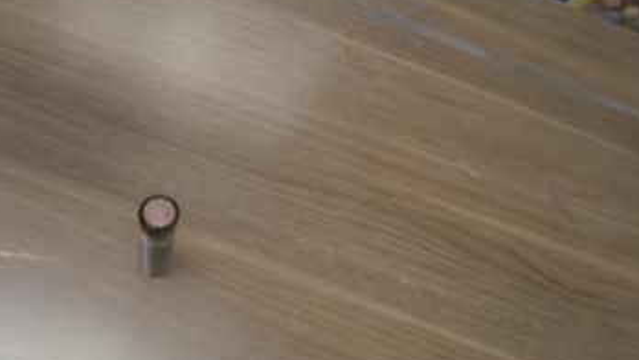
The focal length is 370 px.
Checking: how far is pixel (333,103) from my camera right now?
[A] 22 centimeters [B] 35 centimeters
B
Who is nearer to the camera, the lipstick at pixel (153,217) or pixel (507,309)?
[A] the lipstick at pixel (153,217) [B] pixel (507,309)
A
Tell me the distance between pixel (507,309) and pixel (145,96).
[A] 32 centimeters [B] 20 centimeters [C] 52 centimeters [D] 83 centimeters
A
How far does pixel (145,96) lie from the point of view of this shot?
[A] 14 centimeters [B] 3 centimeters [C] 7 centimeters [D] 27 centimeters
D
